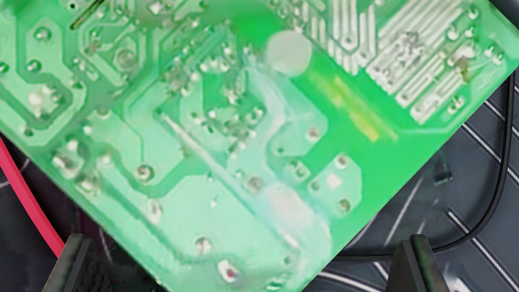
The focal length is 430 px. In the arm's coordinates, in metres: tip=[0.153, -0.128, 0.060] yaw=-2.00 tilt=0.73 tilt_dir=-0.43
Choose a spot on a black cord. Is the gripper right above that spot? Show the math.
Black cord: pixel (509, 97)
Spot straight below the gripper: (250, 243)
Error right in the picture: about 0.093 m
Error up in the picture: about 0.052 m
Picture right, in the arm's axes = (cos(yaw), sin(yaw)) = (cos(-2.00), sin(-2.00)) = (-0.416, -0.909)
Picture up, in the arm's axes = (-sin(yaw), cos(yaw)) = (0.909, -0.416)
Move = error right * picture right + error up * picture up = 0.093 * (-0.416, -0.909) + 0.052 * (0.909, -0.416) = (0.009, -0.106) m
Target = tip + move = (0.153, -0.128) + (0.009, -0.106) = (0.162, -0.234) m
Length of the move = sqrt(0.009^2 + (-0.106)^2) = 0.106 m
Lined up (within 0.02 m)? 0.106 >= 0.02, so no
